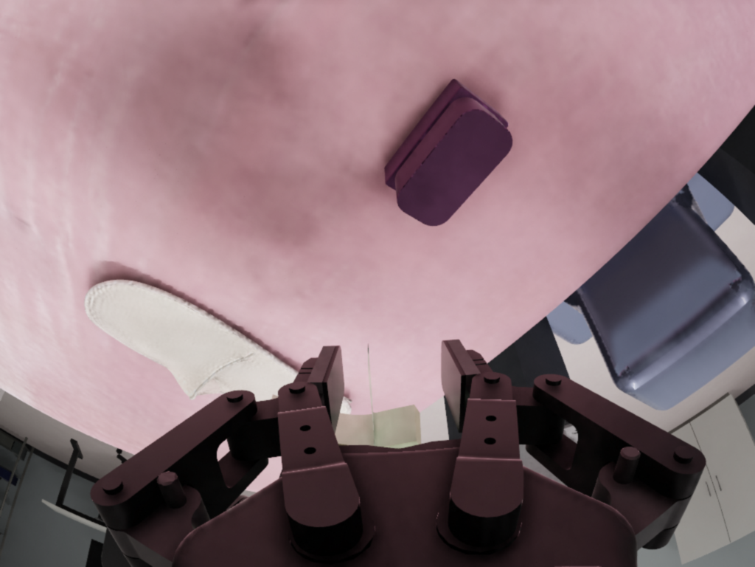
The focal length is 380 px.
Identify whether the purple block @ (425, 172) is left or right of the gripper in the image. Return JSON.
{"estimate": "right"}
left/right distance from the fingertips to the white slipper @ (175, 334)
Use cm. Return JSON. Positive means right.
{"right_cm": -17.0}
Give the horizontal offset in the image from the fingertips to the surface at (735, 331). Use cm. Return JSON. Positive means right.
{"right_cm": 39.2}
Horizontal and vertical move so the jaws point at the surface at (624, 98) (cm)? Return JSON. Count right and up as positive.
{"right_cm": 13.2, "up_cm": 13.3}
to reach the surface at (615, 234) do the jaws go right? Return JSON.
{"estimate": true}
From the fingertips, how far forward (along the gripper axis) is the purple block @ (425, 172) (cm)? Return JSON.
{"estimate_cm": 2.6}
